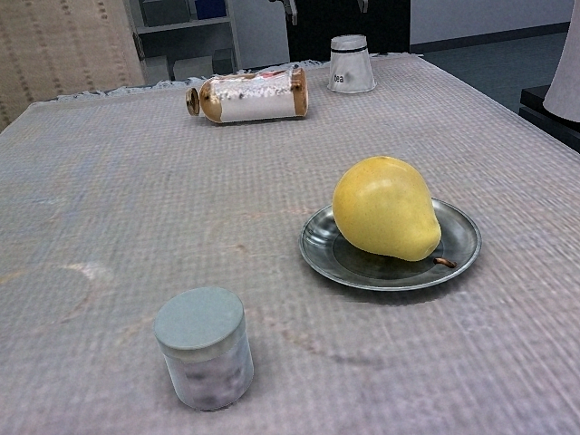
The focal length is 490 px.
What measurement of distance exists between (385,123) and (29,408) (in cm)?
49.4

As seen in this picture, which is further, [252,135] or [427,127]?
[252,135]

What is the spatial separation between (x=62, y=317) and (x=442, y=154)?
398mm

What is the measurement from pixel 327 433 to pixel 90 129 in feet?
2.060

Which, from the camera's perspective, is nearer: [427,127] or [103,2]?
[427,127]

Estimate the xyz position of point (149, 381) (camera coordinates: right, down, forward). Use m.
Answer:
(-0.085, 0.100, 0.300)

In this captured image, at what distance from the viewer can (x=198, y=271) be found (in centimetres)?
39.4

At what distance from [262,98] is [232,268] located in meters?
0.332

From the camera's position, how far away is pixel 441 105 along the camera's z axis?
2.183 feet

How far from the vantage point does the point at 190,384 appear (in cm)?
26.6

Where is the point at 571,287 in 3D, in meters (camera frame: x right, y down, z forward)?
(0.189, 0.047, 0.332)

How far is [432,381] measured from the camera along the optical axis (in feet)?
0.913

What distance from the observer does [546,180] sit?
460mm

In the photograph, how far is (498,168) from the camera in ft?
1.614

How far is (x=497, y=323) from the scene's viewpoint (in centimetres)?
31.1

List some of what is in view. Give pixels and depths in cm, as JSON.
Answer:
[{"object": "yellow pear", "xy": [372, 208], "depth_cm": 34.5}, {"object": "small round container", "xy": [220, 372], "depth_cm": 26.4}, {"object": "amber drink bottle", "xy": [251, 89], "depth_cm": 65.5}]

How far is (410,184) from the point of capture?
0.349 metres
